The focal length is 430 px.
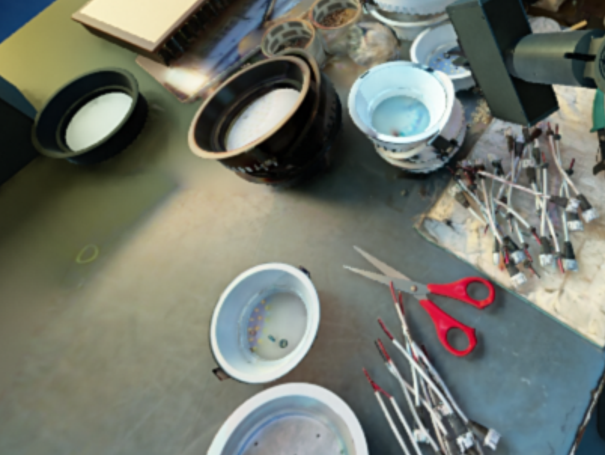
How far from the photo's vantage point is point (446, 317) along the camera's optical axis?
1.561ft

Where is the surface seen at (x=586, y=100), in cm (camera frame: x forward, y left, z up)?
(49.8, -38.1, 16.8)

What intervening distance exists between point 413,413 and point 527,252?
207mm

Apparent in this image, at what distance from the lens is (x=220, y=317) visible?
535mm

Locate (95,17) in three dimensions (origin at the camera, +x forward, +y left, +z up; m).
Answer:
(0.843, 0.366, 0.390)

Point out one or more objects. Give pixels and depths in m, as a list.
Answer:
- black housing [83,106]: 0.805 m

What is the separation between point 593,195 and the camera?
0.457 metres

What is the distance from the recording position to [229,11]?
802 millimetres

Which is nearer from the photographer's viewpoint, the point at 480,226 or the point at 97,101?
the point at 480,226

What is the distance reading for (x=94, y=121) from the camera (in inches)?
30.76

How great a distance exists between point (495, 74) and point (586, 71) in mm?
137

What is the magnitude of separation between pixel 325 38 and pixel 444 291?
16.82 inches

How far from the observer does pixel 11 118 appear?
745mm

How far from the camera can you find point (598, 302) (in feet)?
1.384

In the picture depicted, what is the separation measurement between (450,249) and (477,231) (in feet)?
0.130

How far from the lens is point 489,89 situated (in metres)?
0.462

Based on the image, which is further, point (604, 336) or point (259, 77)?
point (259, 77)
